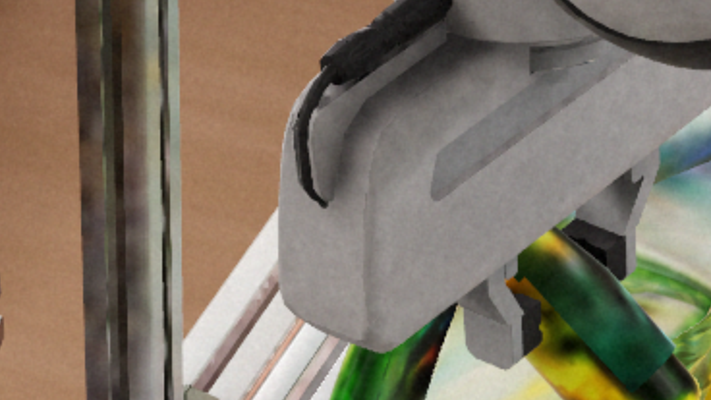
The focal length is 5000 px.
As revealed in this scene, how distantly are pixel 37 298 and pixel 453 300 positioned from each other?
74.85 inches

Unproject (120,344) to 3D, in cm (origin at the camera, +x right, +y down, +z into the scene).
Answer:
(-9.2, 5.7, 196.6)

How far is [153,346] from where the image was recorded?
1.95m

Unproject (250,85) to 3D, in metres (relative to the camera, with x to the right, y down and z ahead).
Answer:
(-0.073, -0.079, 3.462)

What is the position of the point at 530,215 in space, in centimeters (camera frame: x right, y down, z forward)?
(4.9, 0.4, 141.3)

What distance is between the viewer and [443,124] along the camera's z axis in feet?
4.47

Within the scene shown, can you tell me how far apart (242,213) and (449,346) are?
136.4cm

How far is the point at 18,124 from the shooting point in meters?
3.43

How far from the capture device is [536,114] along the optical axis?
1404mm

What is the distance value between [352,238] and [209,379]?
0.72 meters

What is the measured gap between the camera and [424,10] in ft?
4.47

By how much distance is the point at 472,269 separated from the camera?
139.8 centimetres

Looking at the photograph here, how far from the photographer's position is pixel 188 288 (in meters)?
3.29

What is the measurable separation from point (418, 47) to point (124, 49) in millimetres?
504

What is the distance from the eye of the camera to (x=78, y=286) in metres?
3.29

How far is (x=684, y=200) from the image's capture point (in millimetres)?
2077
